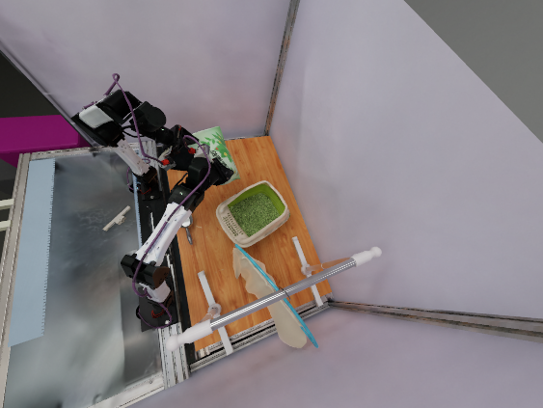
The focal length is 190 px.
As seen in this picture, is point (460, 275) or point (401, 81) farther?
point (401, 81)

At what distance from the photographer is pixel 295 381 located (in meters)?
0.50

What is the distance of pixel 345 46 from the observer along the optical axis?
2.002 ft

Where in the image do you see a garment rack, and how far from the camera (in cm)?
[339, 267], 54.0 cm

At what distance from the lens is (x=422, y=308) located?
0.55m

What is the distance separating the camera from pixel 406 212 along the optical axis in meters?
0.54

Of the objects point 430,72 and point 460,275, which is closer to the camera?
point 430,72

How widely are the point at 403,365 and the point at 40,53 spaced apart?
1458 millimetres

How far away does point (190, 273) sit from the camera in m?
0.97

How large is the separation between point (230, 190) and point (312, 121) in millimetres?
611

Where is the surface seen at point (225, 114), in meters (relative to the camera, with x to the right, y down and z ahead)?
(-0.284, -0.552, 1.206)

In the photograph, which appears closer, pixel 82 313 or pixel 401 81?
pixel 401 81

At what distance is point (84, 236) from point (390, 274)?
4.332 ft

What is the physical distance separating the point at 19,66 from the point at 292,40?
1.06m

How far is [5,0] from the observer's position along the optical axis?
0.61 m

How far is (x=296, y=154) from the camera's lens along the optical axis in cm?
109.7

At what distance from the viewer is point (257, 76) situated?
1.04 metres

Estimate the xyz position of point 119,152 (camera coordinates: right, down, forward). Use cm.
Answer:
(-62.9, -21.1, 83.0)
